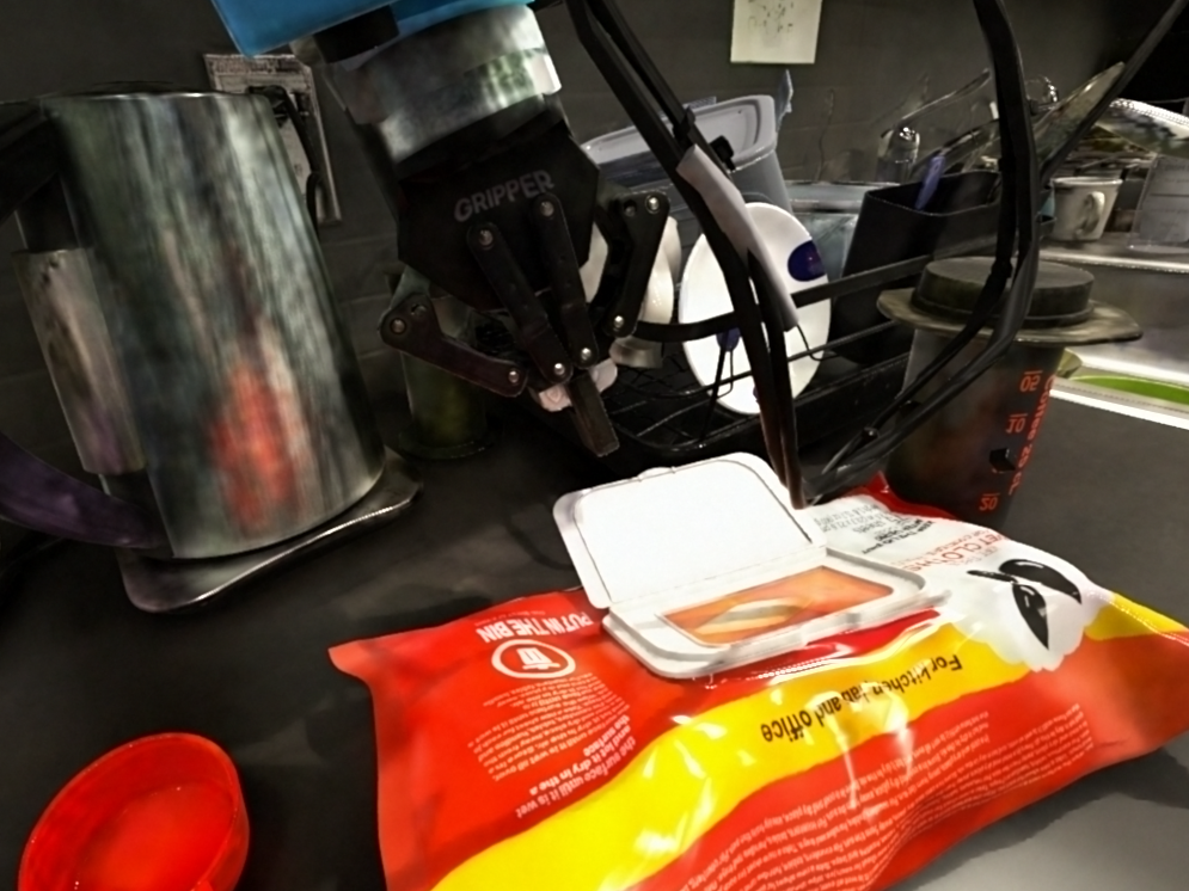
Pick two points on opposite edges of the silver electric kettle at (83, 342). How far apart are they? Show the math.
Actual span ≈ 20.7 cm
Opposite edges: (3, 101), (155, 558)
Apparent span = sqrt((155 - 3)^2 + (558 - 101)^2) = 482 px
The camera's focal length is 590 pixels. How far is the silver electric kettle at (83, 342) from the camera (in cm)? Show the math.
Depth = focal length * actual span / apparent span = 590 * 20.7 / 482 = 25.3 cm
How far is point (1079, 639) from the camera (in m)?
0.197
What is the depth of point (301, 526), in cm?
32.1
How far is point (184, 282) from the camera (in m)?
0.263
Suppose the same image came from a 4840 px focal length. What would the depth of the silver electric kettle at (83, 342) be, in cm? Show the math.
Depth = focal length * actual span / apparent span = 4840 * 20.7 / 482 = 207.9 cm
